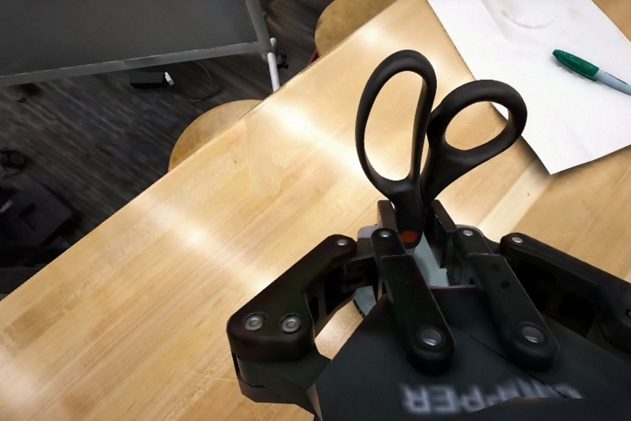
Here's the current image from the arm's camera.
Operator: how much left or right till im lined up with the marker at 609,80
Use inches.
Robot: Around 10.3 inches right.
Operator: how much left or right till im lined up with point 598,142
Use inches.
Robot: Around 9.1 inches right.
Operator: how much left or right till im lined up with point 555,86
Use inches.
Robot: Around 8.1 inches right.
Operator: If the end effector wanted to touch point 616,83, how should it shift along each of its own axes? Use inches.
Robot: Move 10.6 inches right, 2.3 inches up and 8.0 inches forward.
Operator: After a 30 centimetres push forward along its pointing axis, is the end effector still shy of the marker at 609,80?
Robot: No.
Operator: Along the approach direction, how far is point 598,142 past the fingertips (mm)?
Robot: Approx. 157 millimetres.
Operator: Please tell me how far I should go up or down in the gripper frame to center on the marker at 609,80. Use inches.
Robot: Move the gripper 2.5 inches up.
